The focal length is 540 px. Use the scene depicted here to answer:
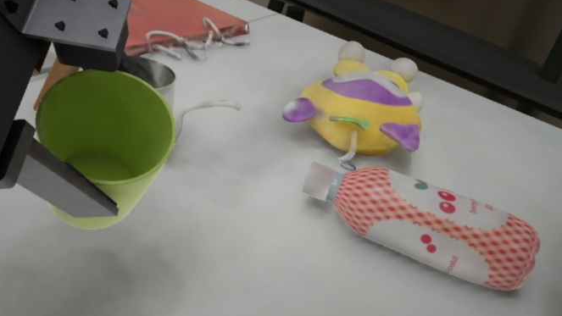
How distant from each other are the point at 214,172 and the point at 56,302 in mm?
200

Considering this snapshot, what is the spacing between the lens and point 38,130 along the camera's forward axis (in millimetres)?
261

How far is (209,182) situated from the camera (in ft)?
1.645

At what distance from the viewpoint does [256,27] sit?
906mm

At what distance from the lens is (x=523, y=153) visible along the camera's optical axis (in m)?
0.722

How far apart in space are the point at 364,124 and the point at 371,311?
0.207 metres

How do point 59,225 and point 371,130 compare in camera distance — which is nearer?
point 59,225

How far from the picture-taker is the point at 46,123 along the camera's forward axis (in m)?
0.285

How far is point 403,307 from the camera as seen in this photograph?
1.376 ft

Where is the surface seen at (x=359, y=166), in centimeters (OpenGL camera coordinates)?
(8.7, -0.9, -59.1)

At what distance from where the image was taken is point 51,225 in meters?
0.409

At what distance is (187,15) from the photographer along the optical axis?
826 millimetres

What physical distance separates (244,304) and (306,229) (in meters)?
0.110

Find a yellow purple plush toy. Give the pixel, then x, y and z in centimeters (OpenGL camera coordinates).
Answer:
(376, 108), at (10.2, 5.3, -56.8)

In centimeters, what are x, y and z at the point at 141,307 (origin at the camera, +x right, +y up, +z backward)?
(-9.4, -10.0, -36.4)

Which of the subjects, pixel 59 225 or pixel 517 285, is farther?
pixel 517 285

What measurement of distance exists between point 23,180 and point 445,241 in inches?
12.76

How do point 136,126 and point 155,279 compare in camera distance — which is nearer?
point 136,126

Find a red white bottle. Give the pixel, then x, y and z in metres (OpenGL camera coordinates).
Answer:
(363,196), at (0.070, -0.032, -0.452)
